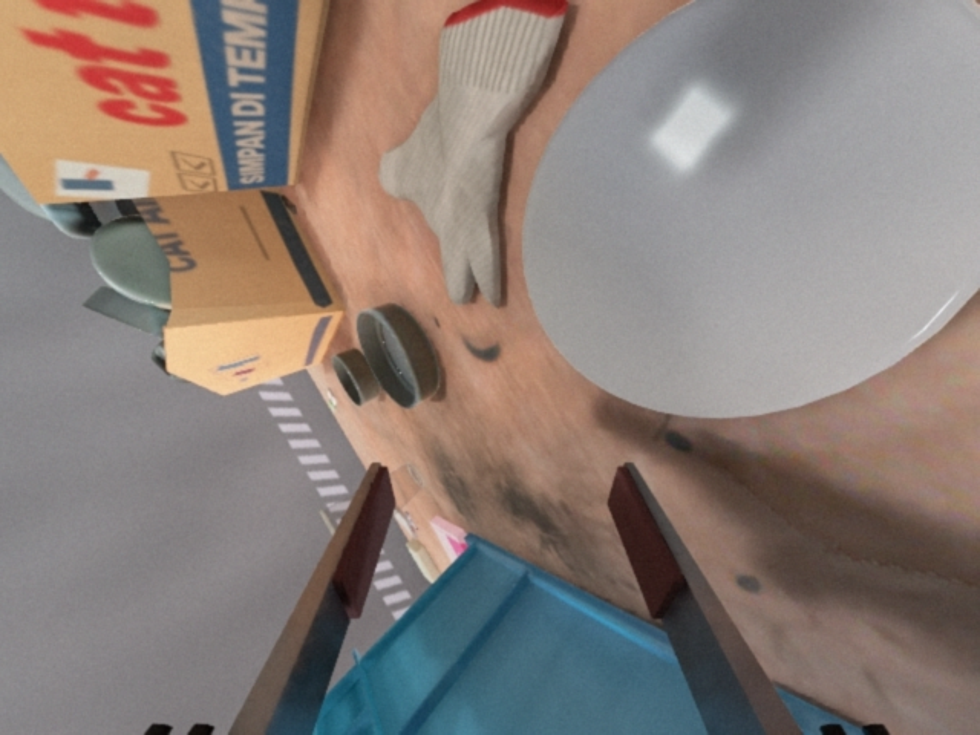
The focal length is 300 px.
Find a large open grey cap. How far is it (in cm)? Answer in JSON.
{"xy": [403, 348], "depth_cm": 27.7}
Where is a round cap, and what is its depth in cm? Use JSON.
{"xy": [132, 250], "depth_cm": 30.6}
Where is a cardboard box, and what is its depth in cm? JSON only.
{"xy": [225, 336], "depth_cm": 37.0}
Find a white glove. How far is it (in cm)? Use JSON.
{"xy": [501, 40], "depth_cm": 12.1}
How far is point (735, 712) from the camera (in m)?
0.065
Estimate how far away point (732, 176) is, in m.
0.074
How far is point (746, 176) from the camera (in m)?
0.072
